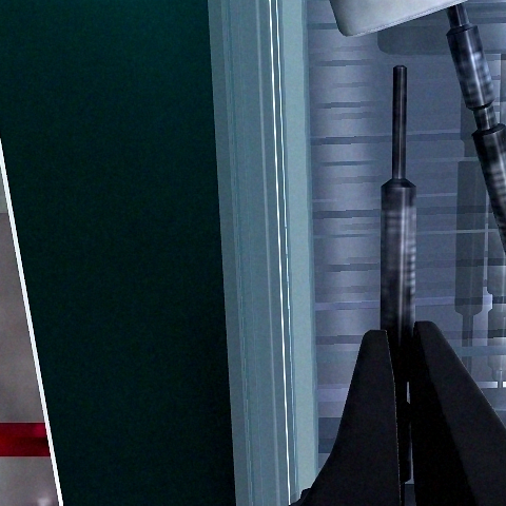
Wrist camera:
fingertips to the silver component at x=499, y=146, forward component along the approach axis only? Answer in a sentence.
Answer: The silver component at x=499, y=146 is 2.4cm ahead.
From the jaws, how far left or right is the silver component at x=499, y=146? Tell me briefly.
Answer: Something like 1.7cm to the right.
